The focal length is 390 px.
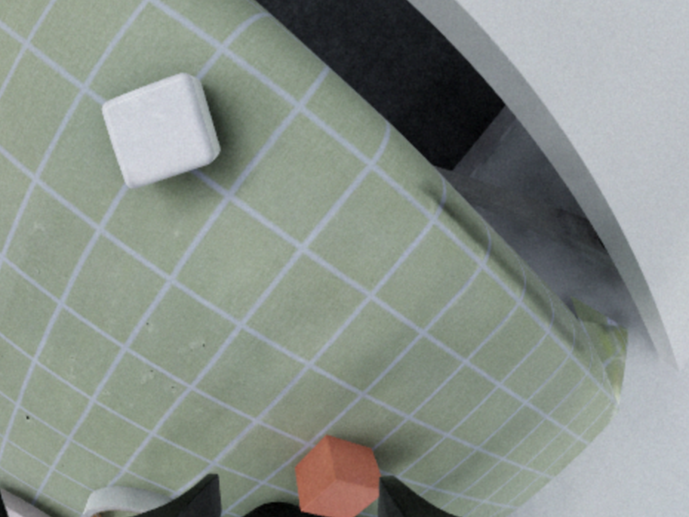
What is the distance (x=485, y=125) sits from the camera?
0.91 metres

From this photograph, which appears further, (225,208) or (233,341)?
(233,341)

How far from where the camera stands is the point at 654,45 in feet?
0.53

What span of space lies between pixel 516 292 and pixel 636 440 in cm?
28.7

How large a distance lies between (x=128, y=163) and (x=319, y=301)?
10.3 cm

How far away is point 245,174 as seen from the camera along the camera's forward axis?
5.98 inches

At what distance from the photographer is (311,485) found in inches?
7.68

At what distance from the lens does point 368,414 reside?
21.4 centimetres

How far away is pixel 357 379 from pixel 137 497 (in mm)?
171

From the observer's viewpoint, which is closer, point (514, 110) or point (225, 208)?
point (225, 208)

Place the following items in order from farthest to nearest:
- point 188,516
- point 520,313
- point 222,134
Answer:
1. point 520,313
2. point 222,134
3. point 188,516

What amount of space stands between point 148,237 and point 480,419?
230 mm

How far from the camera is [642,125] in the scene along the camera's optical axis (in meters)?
0.18

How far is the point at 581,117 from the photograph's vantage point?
0.17m

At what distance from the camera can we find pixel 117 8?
0.11 m

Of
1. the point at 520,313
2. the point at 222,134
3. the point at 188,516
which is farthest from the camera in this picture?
the point at 520,313

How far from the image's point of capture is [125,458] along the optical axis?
0.20 m

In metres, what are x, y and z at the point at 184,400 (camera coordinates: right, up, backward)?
(-0.083, -0.077, -0.187)

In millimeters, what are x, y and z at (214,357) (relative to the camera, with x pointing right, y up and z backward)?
(-63, -50, -180)

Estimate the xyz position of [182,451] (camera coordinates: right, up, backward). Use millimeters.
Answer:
(-93, -117, -200)

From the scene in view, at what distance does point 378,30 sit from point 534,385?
2.647 ft

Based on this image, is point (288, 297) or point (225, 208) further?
point (288, 297)
